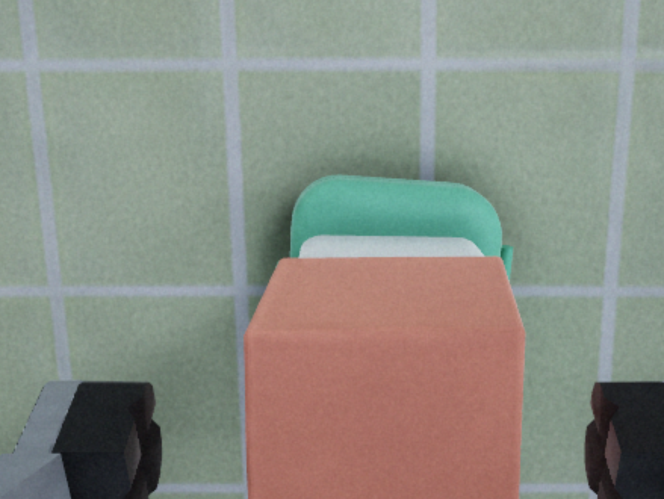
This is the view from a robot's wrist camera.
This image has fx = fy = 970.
distance from camera to the orange block located at (x=404, y=377)?
=> 4.7 inches
If I drew a straight line from the spot at pixel (x=282, y=424) to the spot at pixel (x=613, y=304), how long would it be?
=> 4.2 inches
Report the depth value at the spot at pixel (x=250, y=292).
=> 8.1 inches
Camera distance of the spot at pixel (x=510, y=496)?
=> 4.8 inches
What's the depth of the spot at pixel (x=613, y=304) in this frame?
=> 8.0 inches
How far away does the spot at pixel (x=111, y=274) sit from the point where this was shot?
=> 8.1 inches
Quick sanity check: the spot at pixel (x=282, y=424) more than 3 inches out from the camera?
=> Yes
